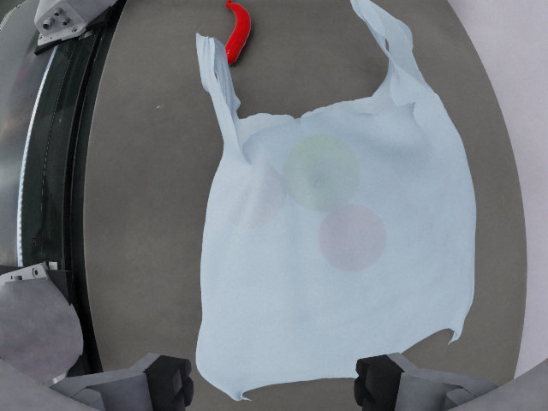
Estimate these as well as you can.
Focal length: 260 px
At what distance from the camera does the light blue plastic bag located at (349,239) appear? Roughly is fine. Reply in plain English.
17 centimeters from the camera.

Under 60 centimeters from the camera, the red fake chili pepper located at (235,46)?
Yes

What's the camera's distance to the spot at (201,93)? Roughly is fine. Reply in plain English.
The camera is 32 centimeters from the spot at (201,93).

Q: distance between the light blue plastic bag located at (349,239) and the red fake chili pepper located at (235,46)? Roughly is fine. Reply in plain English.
Roughly 29 centimeters.

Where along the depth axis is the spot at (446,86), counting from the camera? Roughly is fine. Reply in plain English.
Close to 33 centimeters.

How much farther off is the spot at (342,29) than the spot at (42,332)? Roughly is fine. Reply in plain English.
Close to 14 centimeters.

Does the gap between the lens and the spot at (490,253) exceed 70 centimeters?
No

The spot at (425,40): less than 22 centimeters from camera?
No

